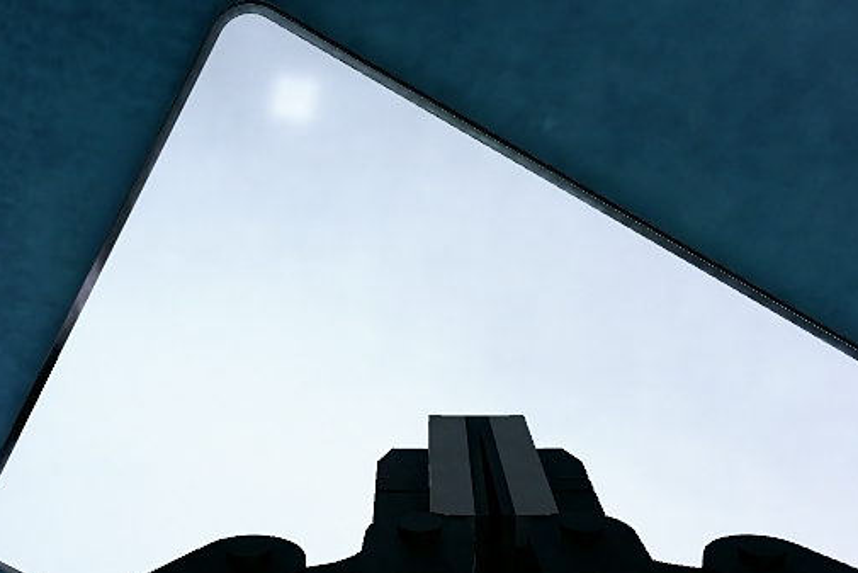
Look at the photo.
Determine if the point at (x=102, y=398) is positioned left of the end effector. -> Yes
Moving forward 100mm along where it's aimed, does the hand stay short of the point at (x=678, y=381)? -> Yes
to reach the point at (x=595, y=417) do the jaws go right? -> Yes
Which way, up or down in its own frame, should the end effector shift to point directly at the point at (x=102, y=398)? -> Down
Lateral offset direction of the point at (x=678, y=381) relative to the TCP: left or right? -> Right
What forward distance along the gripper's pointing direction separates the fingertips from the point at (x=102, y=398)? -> About 256mm
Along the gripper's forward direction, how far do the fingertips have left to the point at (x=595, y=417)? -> About 240mm
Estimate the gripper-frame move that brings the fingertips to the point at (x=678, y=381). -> 82mm to the right / 62mm down / 237mm forward
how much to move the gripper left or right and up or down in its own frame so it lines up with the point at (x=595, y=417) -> 56mm to the right / 76mm down
